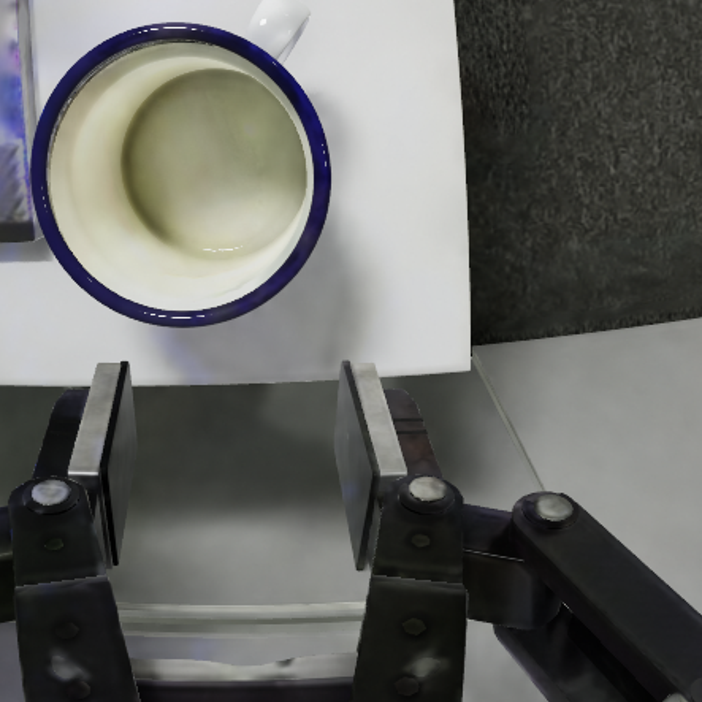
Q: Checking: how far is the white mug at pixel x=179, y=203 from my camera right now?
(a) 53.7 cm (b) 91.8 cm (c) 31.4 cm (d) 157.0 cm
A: c
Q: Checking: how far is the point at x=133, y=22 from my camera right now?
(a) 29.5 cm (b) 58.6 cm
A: a
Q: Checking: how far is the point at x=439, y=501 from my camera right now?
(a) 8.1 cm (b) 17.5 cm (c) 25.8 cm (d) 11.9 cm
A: d
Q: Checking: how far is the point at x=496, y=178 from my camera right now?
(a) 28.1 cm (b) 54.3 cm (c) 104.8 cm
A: c
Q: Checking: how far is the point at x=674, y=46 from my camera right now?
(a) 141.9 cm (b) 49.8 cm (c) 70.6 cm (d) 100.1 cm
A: d
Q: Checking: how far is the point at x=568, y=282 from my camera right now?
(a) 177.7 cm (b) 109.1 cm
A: b
